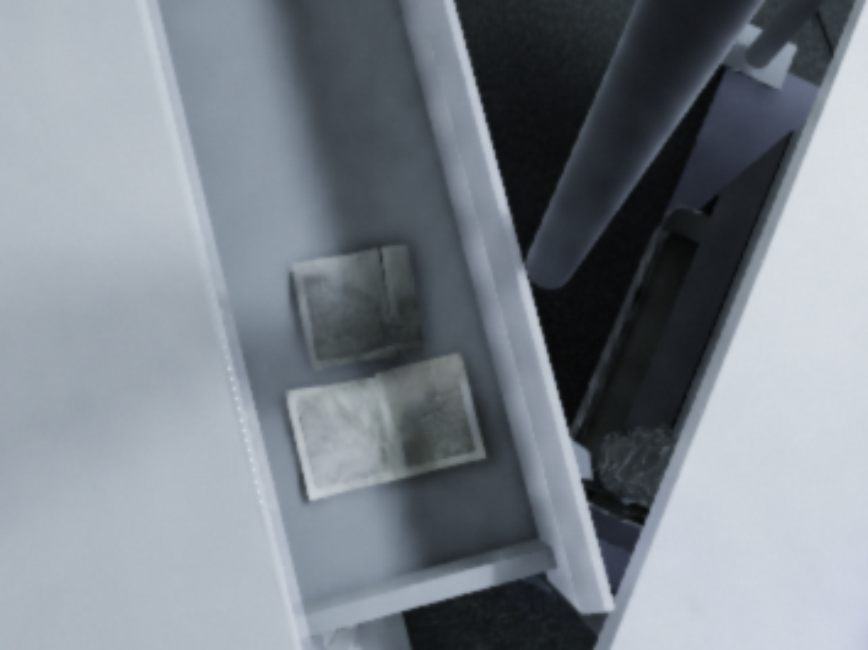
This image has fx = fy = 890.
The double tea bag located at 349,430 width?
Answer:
I'd say 72 mm.
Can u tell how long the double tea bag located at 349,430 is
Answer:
It's about 124 mm long.
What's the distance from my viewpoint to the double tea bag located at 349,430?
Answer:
Approximately 614 mm.
